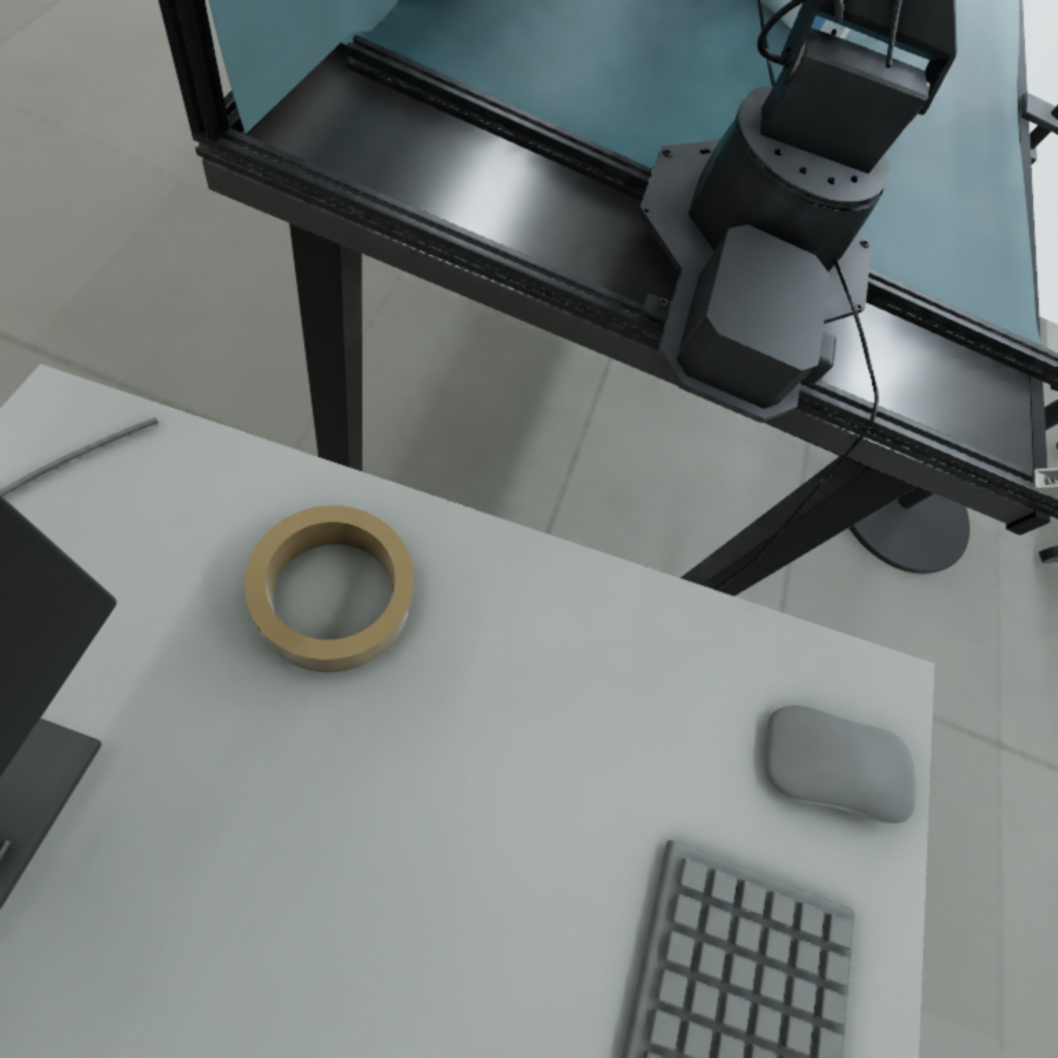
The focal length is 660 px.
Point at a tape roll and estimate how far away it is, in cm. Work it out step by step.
Position in the image: (367, 531)
Endpoints: (245, 588), (412, 588)
Size in the image = 412 - 245 = 167 px
Actual size: about 9.3 cm
Depth = focal length * actual size / size in the image = 660 * 9.3 / 167 = 36.8 cm
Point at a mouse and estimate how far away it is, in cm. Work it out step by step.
Position in the image: (812, 772)
Endpoints: (766, 743), (915, 784)
Size in the image = sqrt((915 - 766)^2 + (784 - 743)^2) = 155 px
Actual size: about 9.7 cm
Depth = focal length * actual size / size in the image = 660 * 9.7 / 155 = 41.3 cm
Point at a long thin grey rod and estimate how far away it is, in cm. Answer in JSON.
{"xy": [77, 453], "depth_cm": 40.8}
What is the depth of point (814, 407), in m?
0.54
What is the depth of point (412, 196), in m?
0.54
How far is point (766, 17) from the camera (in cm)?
78.1
